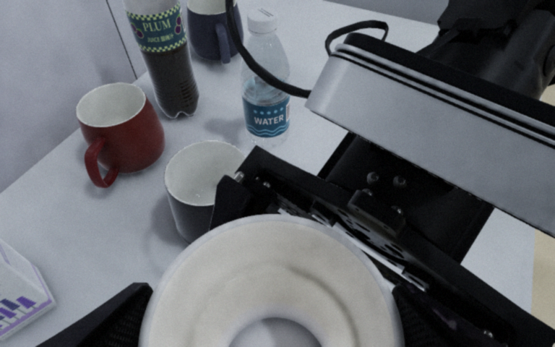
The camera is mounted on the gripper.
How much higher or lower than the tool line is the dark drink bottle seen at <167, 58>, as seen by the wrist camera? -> up: 98 mm
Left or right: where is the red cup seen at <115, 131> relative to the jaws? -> left
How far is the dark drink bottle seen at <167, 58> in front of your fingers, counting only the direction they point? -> 358 mm
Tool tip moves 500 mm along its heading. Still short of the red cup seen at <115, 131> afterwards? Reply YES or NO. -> NO
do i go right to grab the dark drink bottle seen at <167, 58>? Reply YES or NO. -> NO
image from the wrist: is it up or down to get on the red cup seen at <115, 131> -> up
